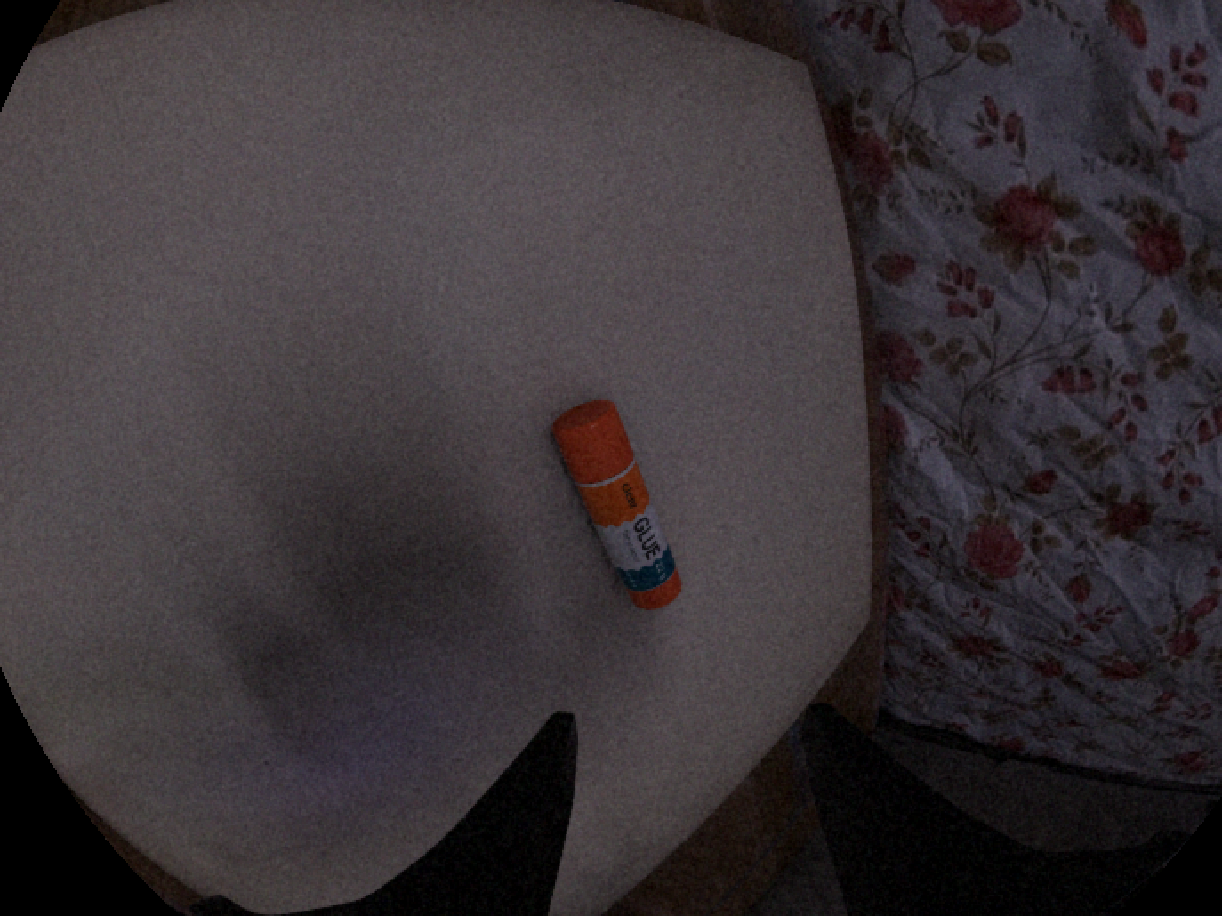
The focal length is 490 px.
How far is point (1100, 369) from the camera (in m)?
0.302
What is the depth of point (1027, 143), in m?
0.272
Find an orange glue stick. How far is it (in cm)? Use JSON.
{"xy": [644, 557], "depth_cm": 20.9}
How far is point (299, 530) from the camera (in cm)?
13.2
